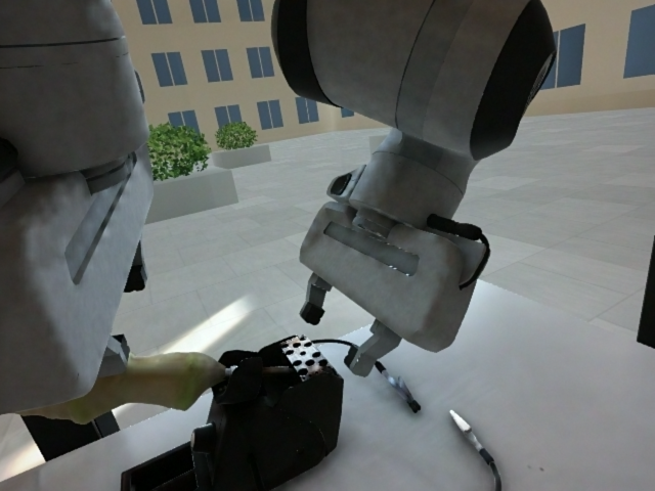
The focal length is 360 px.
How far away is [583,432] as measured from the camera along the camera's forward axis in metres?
0.30

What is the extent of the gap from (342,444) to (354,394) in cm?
6.2

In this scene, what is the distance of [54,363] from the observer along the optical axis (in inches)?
4.97

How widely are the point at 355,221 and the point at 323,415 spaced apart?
0.16 meters

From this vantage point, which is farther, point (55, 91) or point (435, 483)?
point (435, 483)

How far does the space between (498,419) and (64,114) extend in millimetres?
382

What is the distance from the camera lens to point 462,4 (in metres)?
0.19

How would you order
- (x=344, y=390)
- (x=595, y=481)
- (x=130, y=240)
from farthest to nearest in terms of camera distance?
(x=344, y=390), (x=595, y=481), (x=130, y=240)

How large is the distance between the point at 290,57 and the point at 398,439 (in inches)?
12.74

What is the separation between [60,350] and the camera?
12.7 cm

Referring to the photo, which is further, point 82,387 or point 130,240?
point 130,240

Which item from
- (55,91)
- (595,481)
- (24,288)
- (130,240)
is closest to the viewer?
(24,288)

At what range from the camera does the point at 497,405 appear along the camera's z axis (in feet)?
1.12

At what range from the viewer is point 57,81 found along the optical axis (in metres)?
0.13

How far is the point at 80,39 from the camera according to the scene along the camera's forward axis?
0.445 ft

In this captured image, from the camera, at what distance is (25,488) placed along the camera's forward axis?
33.1cm

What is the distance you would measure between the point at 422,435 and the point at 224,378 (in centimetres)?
18.4

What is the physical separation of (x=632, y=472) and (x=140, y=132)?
401 millimetres

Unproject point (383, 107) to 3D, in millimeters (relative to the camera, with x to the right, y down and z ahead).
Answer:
(36, -89, 231)

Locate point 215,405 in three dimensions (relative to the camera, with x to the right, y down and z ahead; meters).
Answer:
(-0.093, 0.133, 0.297)

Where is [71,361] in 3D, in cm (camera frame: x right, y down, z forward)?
(-9.4, 4.3, 13.2)

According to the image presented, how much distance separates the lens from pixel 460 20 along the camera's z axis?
0.620 feet

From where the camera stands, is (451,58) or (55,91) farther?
(451,58)
